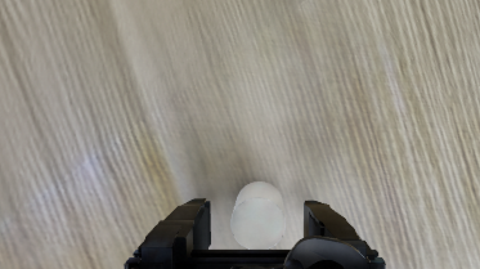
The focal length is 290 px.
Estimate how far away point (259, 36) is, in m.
0.172
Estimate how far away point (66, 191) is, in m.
0.181
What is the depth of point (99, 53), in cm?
17.4
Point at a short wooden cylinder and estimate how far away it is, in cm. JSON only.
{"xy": [255, 231], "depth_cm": 15.0}
